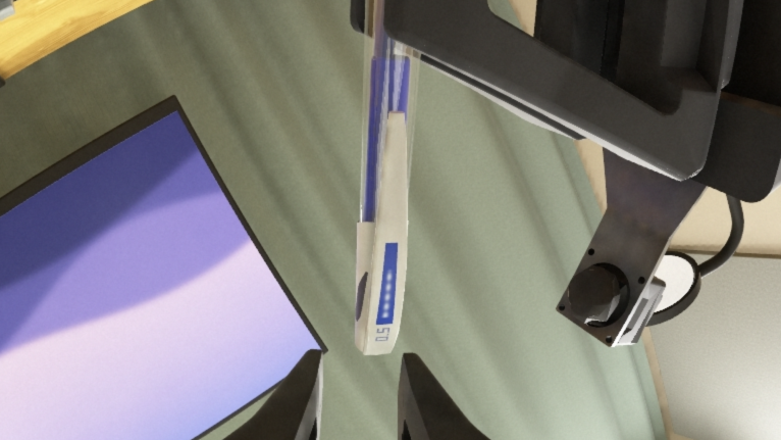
- the spot at pixel (723,26) less than 30 centimetres from the end effector fingertips
= yes
- Gripper needs to go left or right to reach the spot at pixel (119,215)?
= left
- Along the tool's pointing axis, how far past the tip is the spot at pixel (119,215) in cm? A rough figure will do.
= 32
